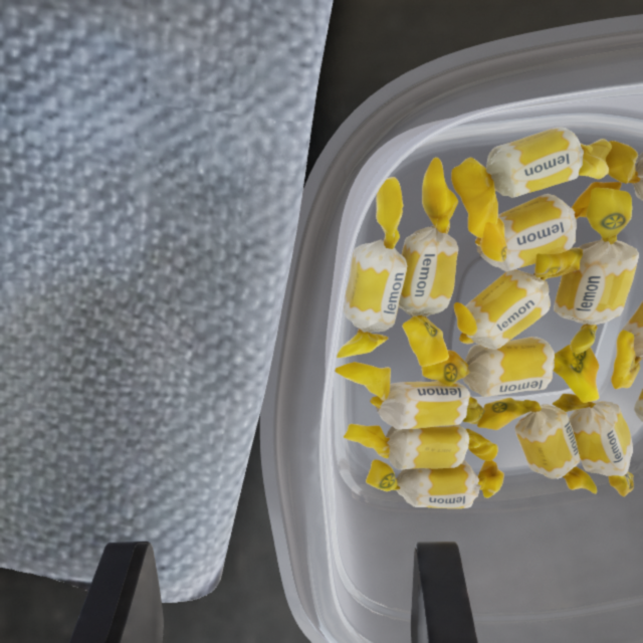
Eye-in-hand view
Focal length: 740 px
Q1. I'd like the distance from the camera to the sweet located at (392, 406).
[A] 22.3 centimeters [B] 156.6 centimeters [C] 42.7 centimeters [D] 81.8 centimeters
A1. A

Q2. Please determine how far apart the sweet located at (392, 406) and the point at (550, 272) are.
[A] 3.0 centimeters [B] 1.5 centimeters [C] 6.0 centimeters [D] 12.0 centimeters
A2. C

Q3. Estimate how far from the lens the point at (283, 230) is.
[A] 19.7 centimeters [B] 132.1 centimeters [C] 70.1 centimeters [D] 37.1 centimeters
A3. A

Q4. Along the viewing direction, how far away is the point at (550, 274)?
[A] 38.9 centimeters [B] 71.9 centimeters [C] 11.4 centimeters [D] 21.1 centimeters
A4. D

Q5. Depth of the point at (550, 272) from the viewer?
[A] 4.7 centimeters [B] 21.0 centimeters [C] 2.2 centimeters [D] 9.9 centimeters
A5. B

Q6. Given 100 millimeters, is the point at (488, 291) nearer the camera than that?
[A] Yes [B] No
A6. B

